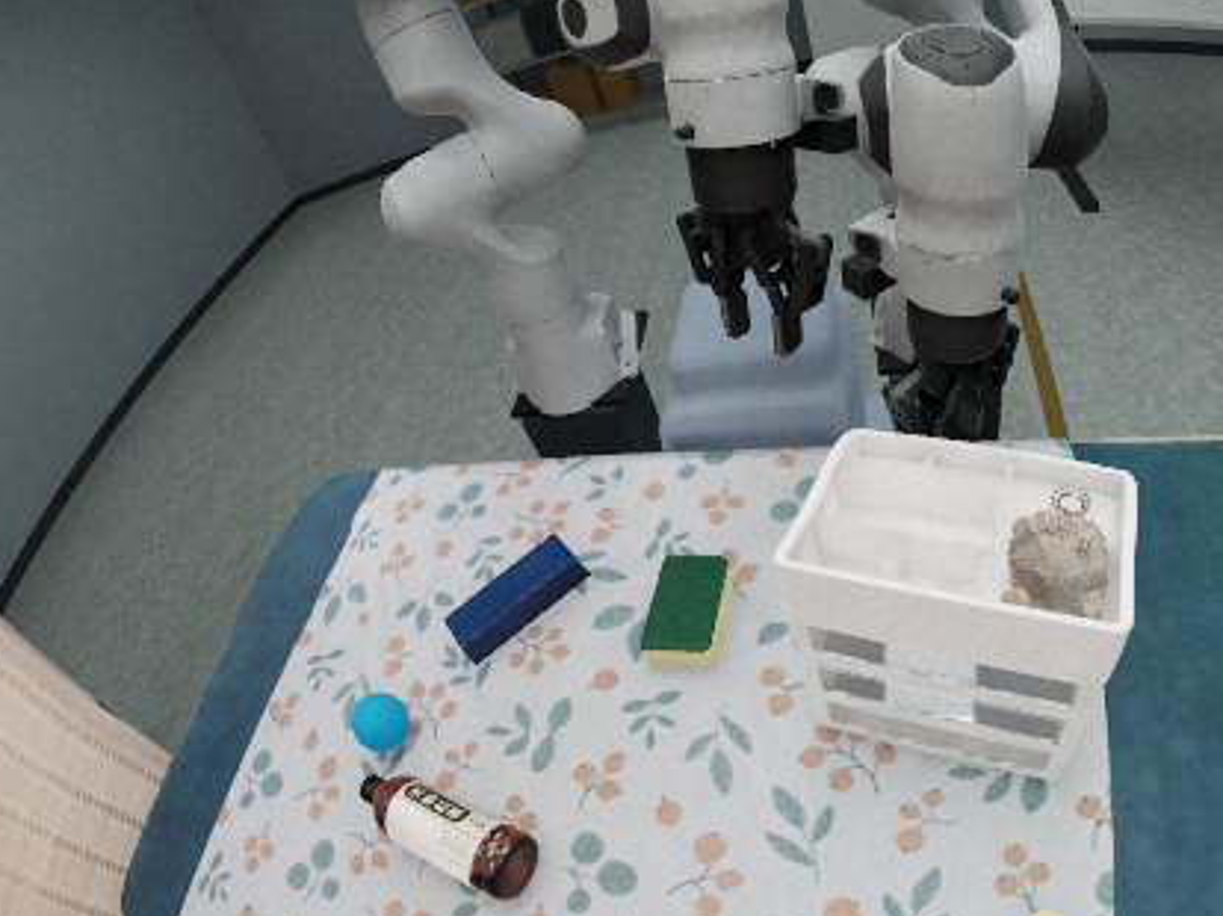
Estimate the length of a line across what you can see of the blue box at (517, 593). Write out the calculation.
Physical size ≈ 15.1 cm
Edges: (458, 641), (570, 552)
Size in the image = √((570 − 458)² + (641 − 552)²) = 143 px
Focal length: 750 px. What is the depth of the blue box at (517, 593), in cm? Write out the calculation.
Distance from the camera = focal length × physical size ÷ size in the image = 750 × 15.1 ÷ 143 = 79.2 cm
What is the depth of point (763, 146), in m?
0.449
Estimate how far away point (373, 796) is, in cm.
63.0
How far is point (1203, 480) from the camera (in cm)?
68.9
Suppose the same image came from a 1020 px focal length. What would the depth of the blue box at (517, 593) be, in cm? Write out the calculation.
Distance from the camera = focal length × physical size ÷ size in the image = 1020 × 15.1 ÷ 143 = 107.7 cm
